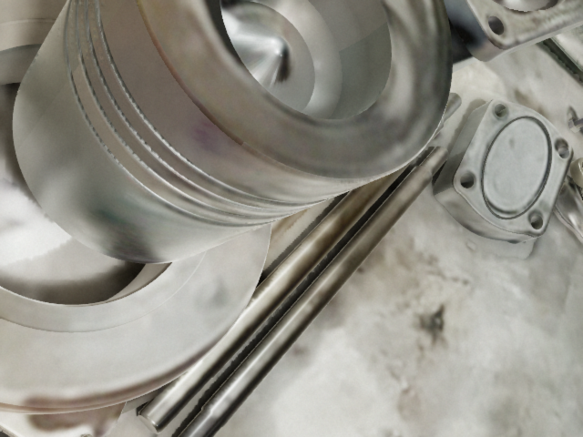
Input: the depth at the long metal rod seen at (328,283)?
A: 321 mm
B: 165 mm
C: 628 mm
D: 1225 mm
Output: A
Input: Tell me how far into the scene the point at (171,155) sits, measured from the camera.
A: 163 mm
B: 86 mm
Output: A
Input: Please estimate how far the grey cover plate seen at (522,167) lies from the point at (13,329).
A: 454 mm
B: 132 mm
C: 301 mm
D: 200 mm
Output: C
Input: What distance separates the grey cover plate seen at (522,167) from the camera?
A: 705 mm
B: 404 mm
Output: B
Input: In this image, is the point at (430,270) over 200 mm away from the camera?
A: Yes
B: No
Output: A
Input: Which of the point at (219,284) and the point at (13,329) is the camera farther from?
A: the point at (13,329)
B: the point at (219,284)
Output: B
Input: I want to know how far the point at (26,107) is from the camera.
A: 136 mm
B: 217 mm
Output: B
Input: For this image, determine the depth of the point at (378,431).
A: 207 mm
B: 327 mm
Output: B
